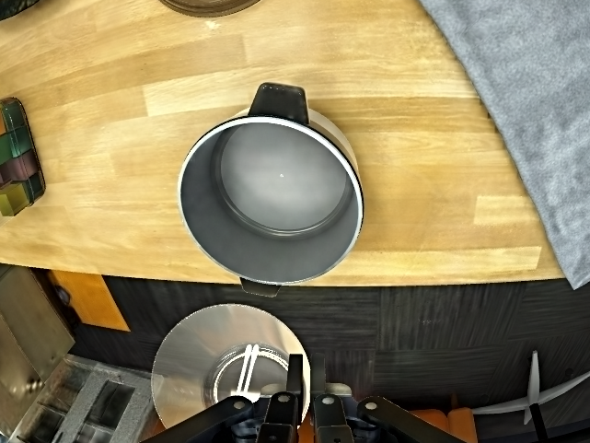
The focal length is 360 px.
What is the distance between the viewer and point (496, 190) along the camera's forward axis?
25.8 centimetres

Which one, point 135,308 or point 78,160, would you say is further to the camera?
point 135,308

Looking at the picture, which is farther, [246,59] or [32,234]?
[32,234]

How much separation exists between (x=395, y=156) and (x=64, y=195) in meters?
0.33

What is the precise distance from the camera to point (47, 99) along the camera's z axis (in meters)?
0.27

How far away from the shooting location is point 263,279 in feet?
0.86

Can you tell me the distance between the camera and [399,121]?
0.801 ft

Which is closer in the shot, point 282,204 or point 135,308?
point 282,204

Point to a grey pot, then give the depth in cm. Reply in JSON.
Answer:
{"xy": [302, 190], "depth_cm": 28.2}

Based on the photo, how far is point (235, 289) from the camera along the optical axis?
1392mm

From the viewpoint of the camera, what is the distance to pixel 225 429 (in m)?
0.14

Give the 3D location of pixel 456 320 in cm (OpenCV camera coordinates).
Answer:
(65.1, 40.8, 131.6)

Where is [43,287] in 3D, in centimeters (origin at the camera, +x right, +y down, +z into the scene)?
(-130.1, 34.5, 151.8)

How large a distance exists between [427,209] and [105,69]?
0.29 meters

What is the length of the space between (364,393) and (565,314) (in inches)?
41.58

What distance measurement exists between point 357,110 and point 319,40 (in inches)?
2.27

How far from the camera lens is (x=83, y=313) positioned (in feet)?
5.61

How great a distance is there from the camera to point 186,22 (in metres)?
0.23
